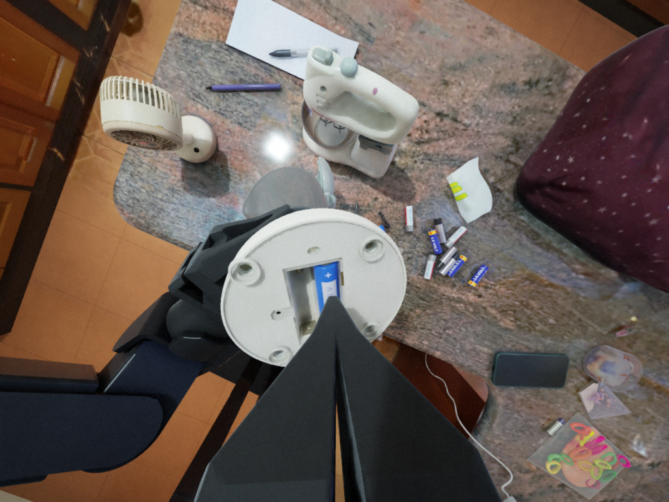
<question>The white notepad seen at x=289, y=31 is how far from the camera? (in centimeters) Reply in plain English.</question>
<answer>Roughly 40.1 cm from the viewpoint.</answer>
<question>What is the depth value of the cream desk fan seen at x=157, y=133? (in centimeters) Reply in plain English.</question>
<answer>Close to 28.4 cm.</answer>
<question>which of the white stand mixer seen at x=377, y=109 and the black phone seen at x=510, y=374 does the camera see from farther away
Reply in plain English.</question>
<answer>It would be the black phone.</answer>
<question>Depth estimate for the surface at x=600, y=171, please. (in centimeters) Reply in plain English.</question>
<answer>31.7 cm from the camera.</answer>
<question>Work out how far the white wavy sheet seen at x=470, y=208 is from the camera's viewpoint. (in centimeters) Reply in plain English.</question>
<answer>44.5 cm, roughly.</answer>
